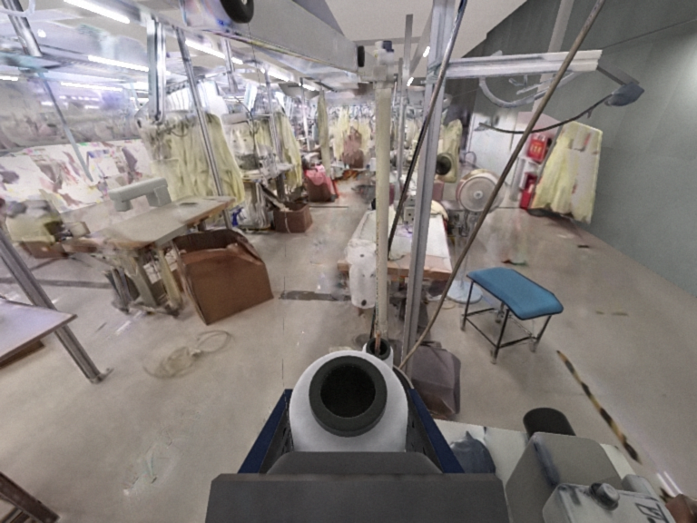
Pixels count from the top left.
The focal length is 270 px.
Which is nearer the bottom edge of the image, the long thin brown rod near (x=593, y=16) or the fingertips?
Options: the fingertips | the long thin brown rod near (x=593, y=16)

the fingertips

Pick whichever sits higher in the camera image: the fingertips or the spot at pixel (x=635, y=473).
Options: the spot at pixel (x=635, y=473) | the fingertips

the fingertips

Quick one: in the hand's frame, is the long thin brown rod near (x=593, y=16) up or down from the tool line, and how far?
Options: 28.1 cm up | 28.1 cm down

28.1 cm up

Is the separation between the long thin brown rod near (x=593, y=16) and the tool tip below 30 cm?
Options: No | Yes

No

